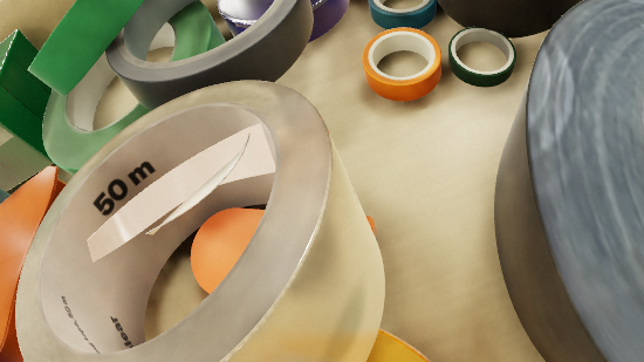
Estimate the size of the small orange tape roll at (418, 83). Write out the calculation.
Physical size ≈ 3.3 cm
Edges: (363, 64), (441, 64)
Apparent size = 441 - 363 = 78 px
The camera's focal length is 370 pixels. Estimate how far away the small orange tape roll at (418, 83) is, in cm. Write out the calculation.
Distance from the camera = focal length * physical size / apparent size = 370 * 3.3 / 78 = 15.7 cm
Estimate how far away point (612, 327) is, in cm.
6.0
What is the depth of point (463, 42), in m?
0.17
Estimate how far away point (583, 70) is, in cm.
9.4
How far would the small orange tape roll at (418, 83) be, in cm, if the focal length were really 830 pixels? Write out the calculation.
Distance from the camera = focal length * physical size / apparent size = 830 * 3.3 / 78 = 35.1 cm
